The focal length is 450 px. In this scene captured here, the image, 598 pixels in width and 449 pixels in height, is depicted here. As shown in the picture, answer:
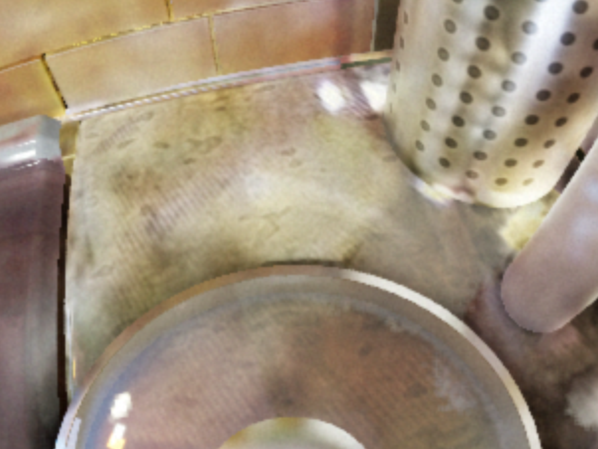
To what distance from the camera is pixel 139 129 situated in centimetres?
24.6

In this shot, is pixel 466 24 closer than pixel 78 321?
Yes

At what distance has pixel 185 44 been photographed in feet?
0.774

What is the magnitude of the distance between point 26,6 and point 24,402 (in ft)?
0.622

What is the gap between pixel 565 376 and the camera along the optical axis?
0.165 meters

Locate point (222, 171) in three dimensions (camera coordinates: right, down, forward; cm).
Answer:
(-3.9, -2.7, 22.8)

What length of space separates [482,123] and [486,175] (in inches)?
1.21

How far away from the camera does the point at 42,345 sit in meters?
0.171

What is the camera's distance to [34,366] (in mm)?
163

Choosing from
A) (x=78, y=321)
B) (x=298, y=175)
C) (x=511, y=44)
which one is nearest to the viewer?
(x=511, y=44)

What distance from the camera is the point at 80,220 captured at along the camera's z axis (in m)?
0.212

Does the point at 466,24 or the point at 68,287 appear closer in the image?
the point at 466,24

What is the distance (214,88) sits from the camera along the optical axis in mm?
262

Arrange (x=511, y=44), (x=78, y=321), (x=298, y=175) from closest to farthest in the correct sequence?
1. (x=511, y=44)
2. (x=78, y=321)
3. (x=298, y=175)

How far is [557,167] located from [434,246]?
7.3 centimetres

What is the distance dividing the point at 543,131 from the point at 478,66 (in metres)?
0.042

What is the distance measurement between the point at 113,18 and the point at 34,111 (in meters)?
0.084

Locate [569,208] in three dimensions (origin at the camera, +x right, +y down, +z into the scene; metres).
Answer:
(0.088, -0.004, 0.130)

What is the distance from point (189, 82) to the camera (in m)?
0.259

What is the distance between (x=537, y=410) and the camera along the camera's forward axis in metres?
0.159

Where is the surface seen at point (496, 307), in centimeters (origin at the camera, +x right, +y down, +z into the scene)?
(8.7, 3.8, 18.5)

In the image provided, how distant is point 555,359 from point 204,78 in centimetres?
24.2
